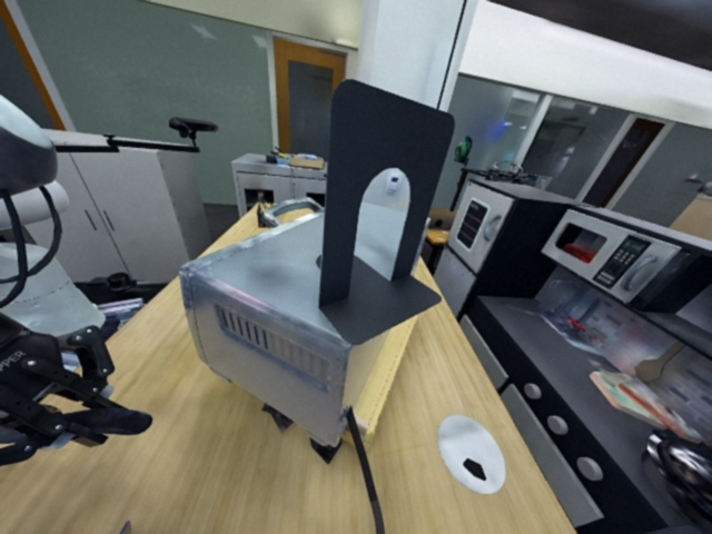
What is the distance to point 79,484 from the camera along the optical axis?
26.0 centimetres

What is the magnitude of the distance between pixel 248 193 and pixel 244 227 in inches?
41.58

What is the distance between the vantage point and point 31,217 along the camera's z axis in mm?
459

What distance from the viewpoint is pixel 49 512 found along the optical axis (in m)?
0.241

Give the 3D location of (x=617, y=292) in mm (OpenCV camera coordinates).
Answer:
(655, 63, 554)

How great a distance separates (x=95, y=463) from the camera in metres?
0.277

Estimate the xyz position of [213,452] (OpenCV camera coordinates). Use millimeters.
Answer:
(-192, 248, 297)

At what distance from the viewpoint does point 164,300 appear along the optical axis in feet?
1.699

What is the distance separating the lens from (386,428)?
1.122 ft

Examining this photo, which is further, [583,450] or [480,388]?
[583,450]

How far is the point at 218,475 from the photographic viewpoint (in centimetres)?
27.9

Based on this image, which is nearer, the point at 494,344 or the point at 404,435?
the point at 404,435

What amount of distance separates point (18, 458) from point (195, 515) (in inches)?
6.68

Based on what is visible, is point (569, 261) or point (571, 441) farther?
point (569, 261)

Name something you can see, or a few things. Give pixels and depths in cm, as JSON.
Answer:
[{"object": "silver toaster oven", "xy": [279, 332], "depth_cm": 19.4}, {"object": "black bookend", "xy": [357, 315], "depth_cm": 19.0}]

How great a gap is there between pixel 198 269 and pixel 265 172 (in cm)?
149.5

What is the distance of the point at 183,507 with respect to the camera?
0.832ft

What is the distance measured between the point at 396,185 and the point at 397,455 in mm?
1589
